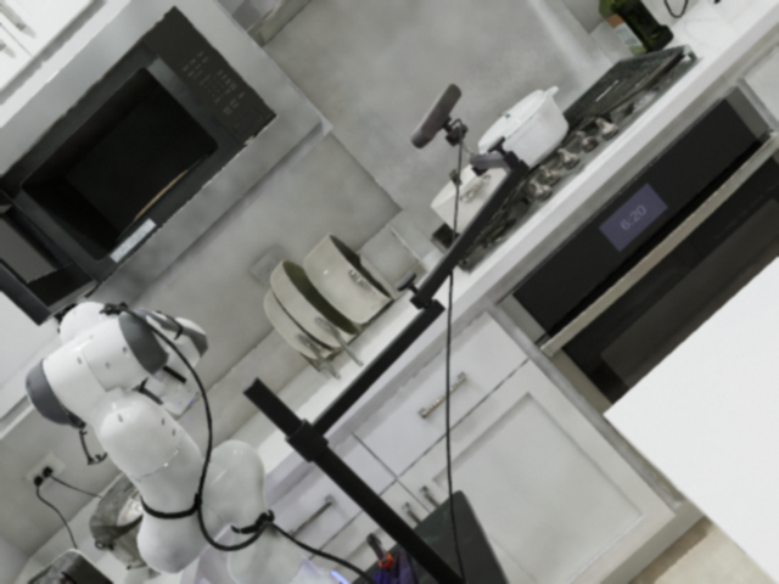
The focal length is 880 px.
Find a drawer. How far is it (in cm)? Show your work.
Pixel: (392, 427)
Endpoints: (399, 388), (442, 435)
Size in the image = √((442 - 399)² + (435 - 388)²) = 64 px
Actual size ≈ 16.1 cm
Depth = focal length × actual size / size in the image = 880 × 16.1 / 64 = 221.4 cm
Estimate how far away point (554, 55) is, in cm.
262.7
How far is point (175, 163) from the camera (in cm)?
243.3
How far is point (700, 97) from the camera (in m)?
2.081
